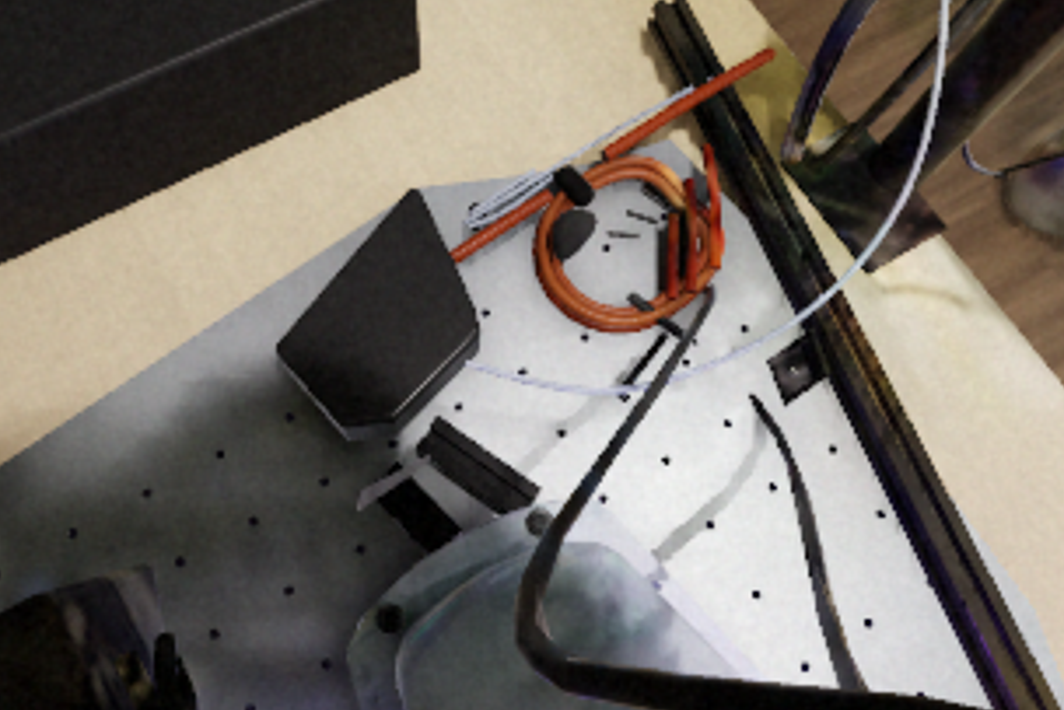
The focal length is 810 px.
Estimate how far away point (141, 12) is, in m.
0.406
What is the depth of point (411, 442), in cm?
42.1
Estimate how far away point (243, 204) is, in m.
0.473
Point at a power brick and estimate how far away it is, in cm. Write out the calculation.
Position in the image: (404, 278)
Edges: (316, 405), (454, 258)
Size in pixels = √((454 − 316)² + (405 − 258)²) = 202 px
True size ≈ 10.3 cm
Depth = focal length × true size ÷ size in pixels = 810 × 10.3 ÷ 202 = 41.3 cm
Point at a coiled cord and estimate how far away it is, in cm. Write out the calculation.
Position in the image: (558, 285)
Edges: (608, 147), (696, 295)
Size in pixels = √((696 − 608)² + (295 − 147)²) = 172 px
True size ≈ 9.6 cm
Depth = focal length × true size ÷ size in pixels = 810 × 9.6 ÷ 172 = 45.2 cm
